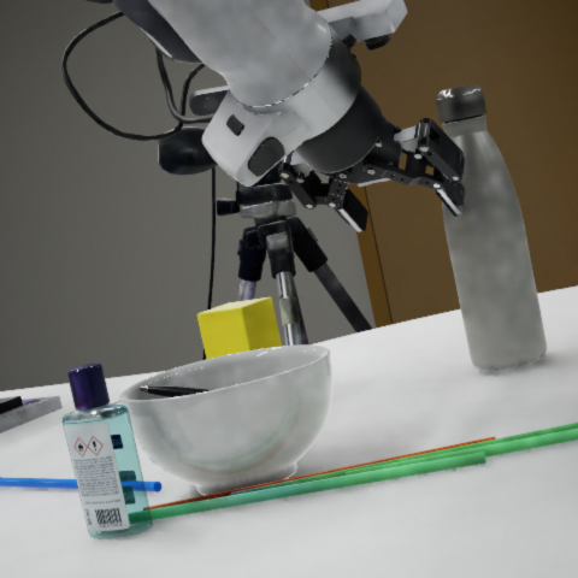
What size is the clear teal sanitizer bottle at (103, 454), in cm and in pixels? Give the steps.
Real size ≈ 8.8 cm
Edges: (93, 408), (121, 538)
Size in the image = sqrt((121 - 93)^2 + (538 - 408)^2) = 133 px
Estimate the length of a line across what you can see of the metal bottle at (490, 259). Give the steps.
Real size ≈ 22.2 cm
Edges: (463, 120), (512, 368)
Size in the image = sqrt((512 - 463)^2 + (368 - 120)^2) = 253 px
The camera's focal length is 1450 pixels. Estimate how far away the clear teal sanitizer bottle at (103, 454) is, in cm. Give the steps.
Distance from the camera = focal length * real size / size in the image = 1450 * 8.8 / 133 = 95.9 cm
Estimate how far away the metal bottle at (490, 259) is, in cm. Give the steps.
Distance from the camera = focal length * real size / size in the image = 1450 * 22.2 / 253 = 127.2 cm
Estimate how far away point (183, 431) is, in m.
0.977
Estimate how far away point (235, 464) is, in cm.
98.9
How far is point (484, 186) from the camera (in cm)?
126.2
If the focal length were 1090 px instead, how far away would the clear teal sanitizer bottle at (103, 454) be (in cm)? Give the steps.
Distance from the camera = focal length * real size / size in the image = 1090 * 8.8 / 133 = 72.1 cm
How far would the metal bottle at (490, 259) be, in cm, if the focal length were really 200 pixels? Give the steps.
Distance from the camera = focal length * real size / size in the image = 200 * 22.2 / 253 = 17.5 cm
